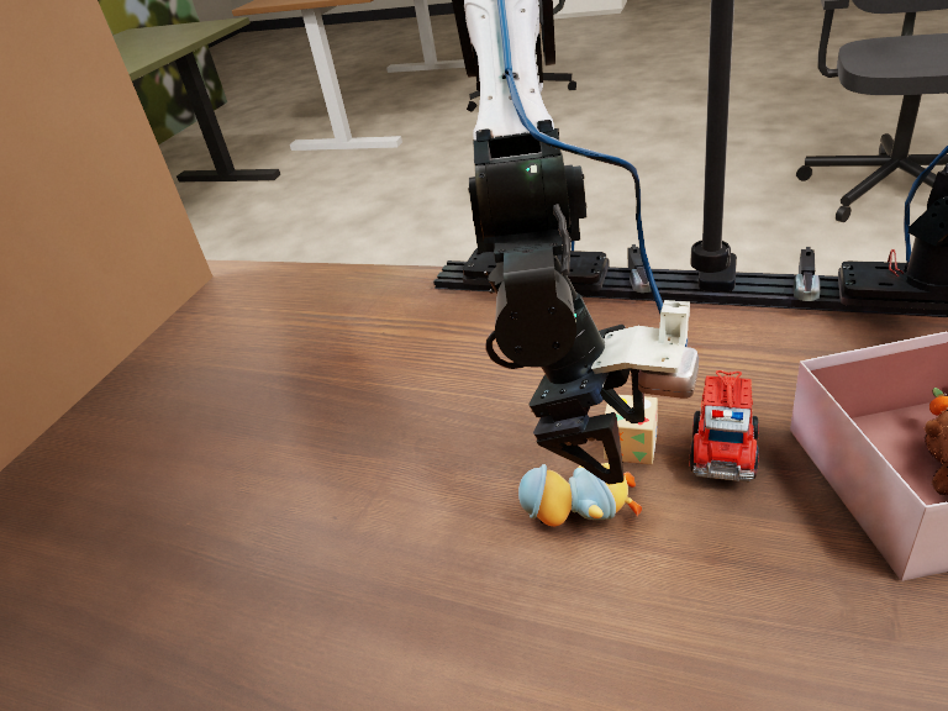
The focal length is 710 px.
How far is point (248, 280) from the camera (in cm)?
118.3
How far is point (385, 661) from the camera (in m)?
0.60
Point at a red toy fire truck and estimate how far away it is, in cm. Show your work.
Position in the image: (721, 453)
Edges: (693, 421), (758, 428)
Span in the image = √((758 - 693)² + (428 - 421)²) = 65 px
Physical span ≈ 6.2 cm
Depth = focal length · physical span / span in the image = 710 · 6.2 / 65 = 67.7 cm
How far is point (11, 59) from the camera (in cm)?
85.0
